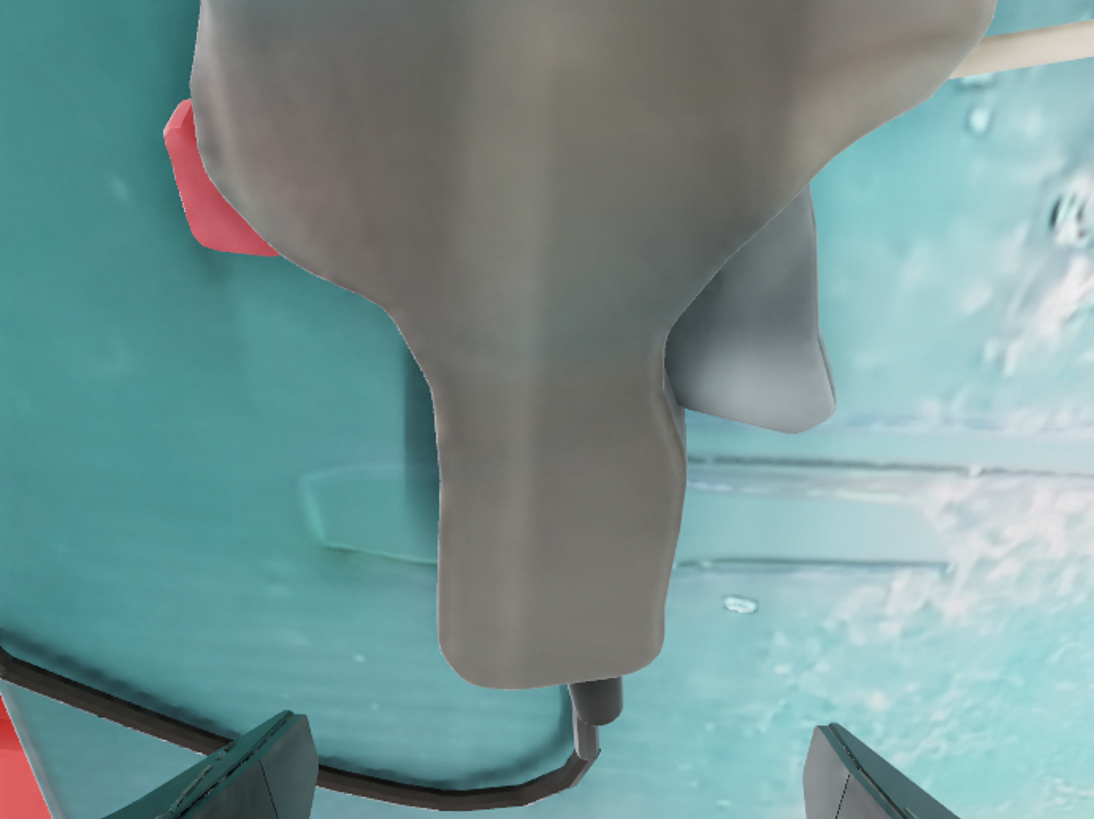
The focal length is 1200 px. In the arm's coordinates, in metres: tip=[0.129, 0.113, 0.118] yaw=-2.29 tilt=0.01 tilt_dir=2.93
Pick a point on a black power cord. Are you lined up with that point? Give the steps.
Black power cord: pixel (411, 797)
Going straight down, the gripper lands at: (568, 502)
Error right in the picture ~ -0.035 m
Error up in the picture ~ -0.116 m
Picture right, in the arm's axes = (cos(yaw), sin(yaw)) = (cos(-2.29), sin(-2.29)) = (-0.659, -0.752)
Picture up, in the arm's axes = (-sin(yaw), cos(yaw)) = (0.752, -0.659)
Move = error right * picture right + error up * picture up = -0.035 * (-0.659, -0.752) + (-0.116) * (0.752, -0.659) = (-0.064, 0.103) m
New position = tip + move = (0.129, 0.113) + (-0.064, 0.103) = (0.065, 0.216) m
Length of the move = sqrt((-0.064)**2 + 0.103**2) = 0.121 m
Lined up (within 0.02 m)? 0.121 >= 0.02, so no
